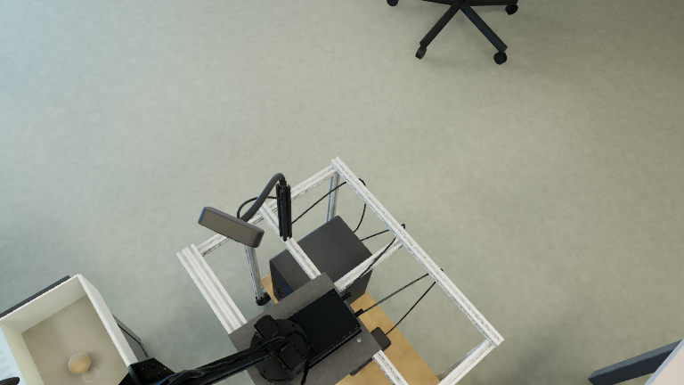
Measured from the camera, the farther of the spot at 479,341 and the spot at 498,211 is the spot at 498,211.
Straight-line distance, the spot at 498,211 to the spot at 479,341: 0.50 meters.
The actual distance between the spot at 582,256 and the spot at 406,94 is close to 0.94 meters.
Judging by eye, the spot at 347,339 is 0.91 meters from the camera.
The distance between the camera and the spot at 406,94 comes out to 2.07 meters.
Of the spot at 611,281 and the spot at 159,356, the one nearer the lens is the spot at 159,356.
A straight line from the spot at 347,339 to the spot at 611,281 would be 1.23 meters long.
